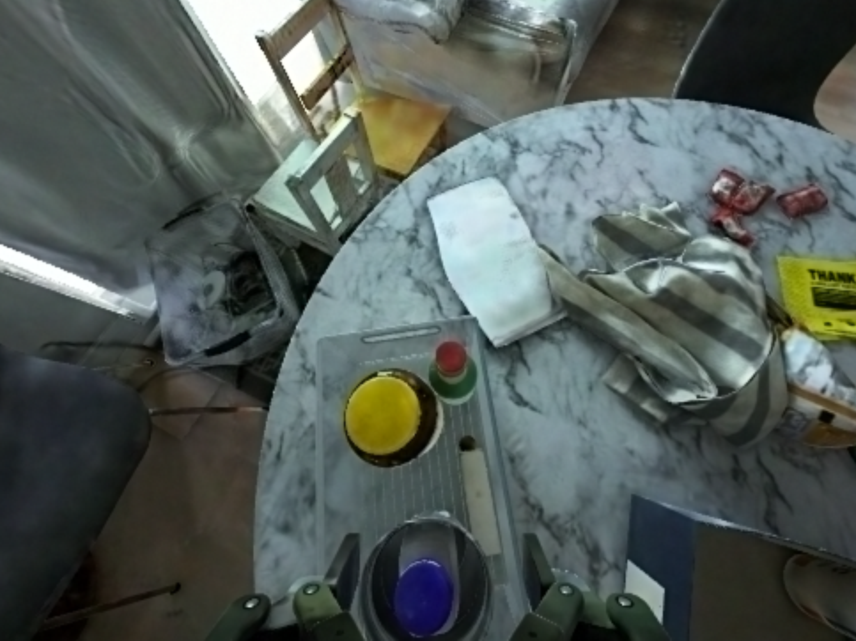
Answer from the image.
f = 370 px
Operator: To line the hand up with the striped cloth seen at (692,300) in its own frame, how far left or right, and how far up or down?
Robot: right by 275 mm, up by 139 mm
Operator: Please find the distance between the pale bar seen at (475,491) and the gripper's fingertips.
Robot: 218 mm
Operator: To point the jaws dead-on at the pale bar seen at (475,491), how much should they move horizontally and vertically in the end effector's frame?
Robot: right by 30 mm, down by 62 mm
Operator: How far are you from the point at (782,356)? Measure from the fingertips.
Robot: 413 mm
